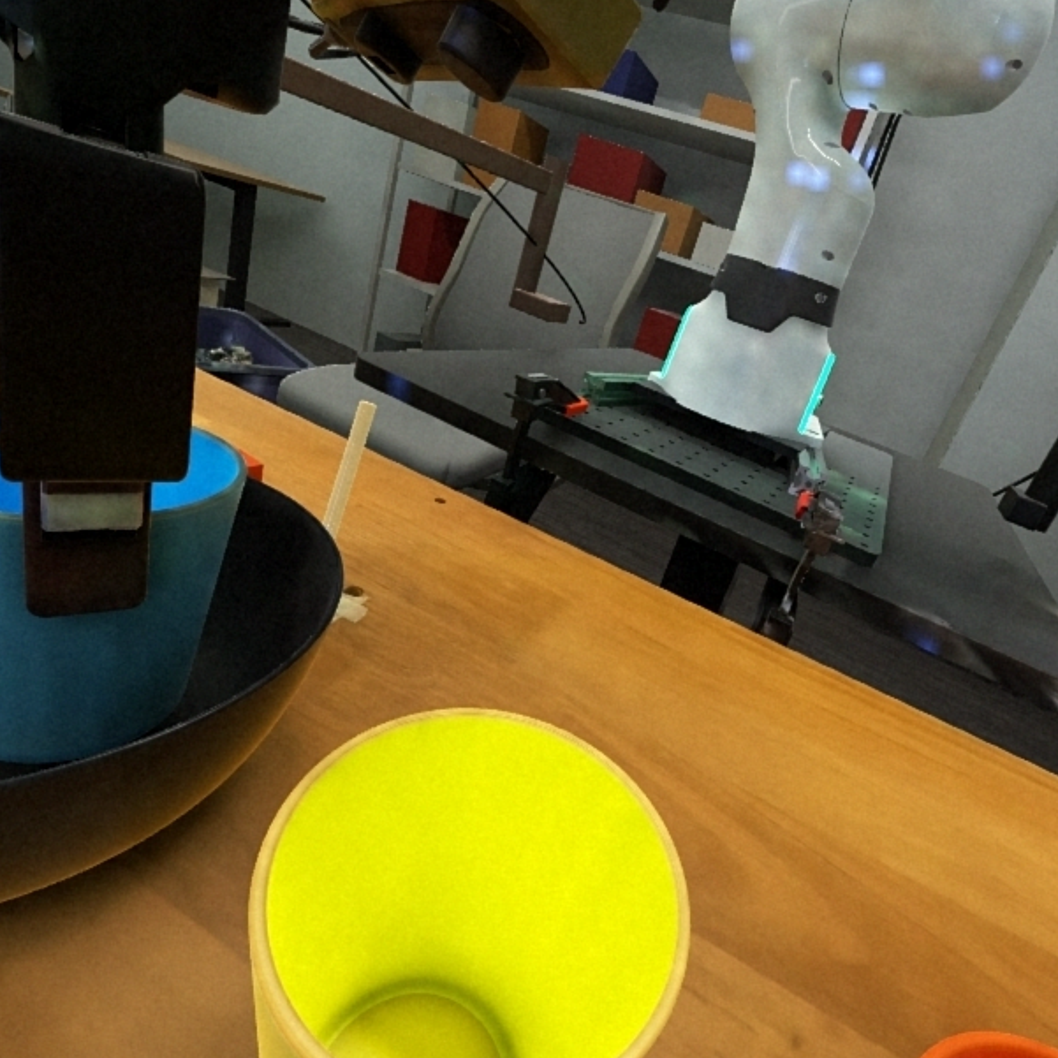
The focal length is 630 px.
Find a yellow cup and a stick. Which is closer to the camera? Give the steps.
Yellow cup: at (432, 990), depth ≈ 16.6 cm
Stick: at (358, 430), depth ≈ 28.5 cm
Depths: 16.6 < 28.5
Closer: yellow cup
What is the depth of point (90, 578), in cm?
14.5
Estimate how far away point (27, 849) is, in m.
0.13
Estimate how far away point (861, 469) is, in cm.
70.7
